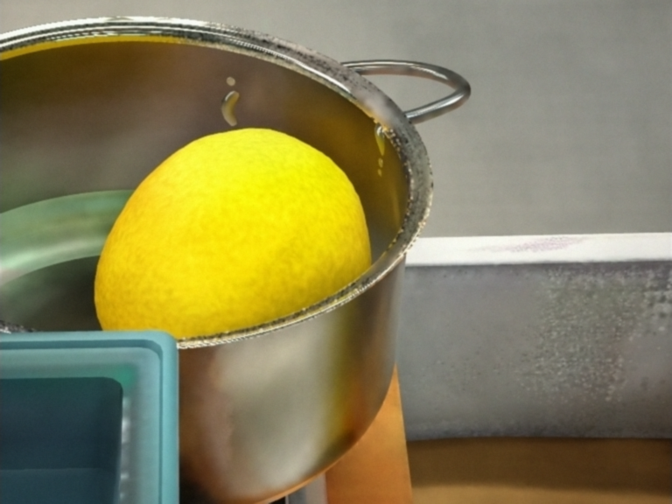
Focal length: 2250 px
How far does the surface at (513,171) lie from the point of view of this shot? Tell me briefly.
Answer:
Roughly 1.55 m from the viewpoint.
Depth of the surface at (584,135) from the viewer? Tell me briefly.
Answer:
About 1.58 m from the camera.
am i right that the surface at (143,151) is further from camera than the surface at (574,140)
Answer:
Nope.
